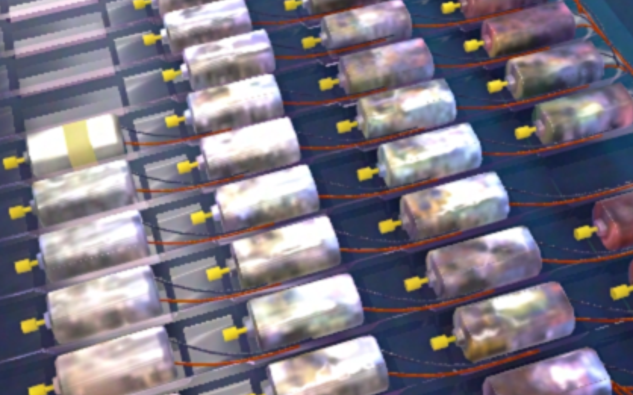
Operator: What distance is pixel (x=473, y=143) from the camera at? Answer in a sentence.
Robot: The distance between the camera and pixel (x=473, y=143) comes out to 231 mm.
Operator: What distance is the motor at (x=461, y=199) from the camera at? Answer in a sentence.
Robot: The distance between the camera and the motor at (x=461, y=199) comes out to 220 mm.
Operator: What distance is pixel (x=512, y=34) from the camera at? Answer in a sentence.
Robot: The distance between the camera and pixel (x=512, y=34) comes out to 255 mm.
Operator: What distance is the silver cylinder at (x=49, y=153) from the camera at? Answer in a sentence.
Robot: The distance between the camera and the silver cylinder at (x=49, y=153) comes out to 240 mm.
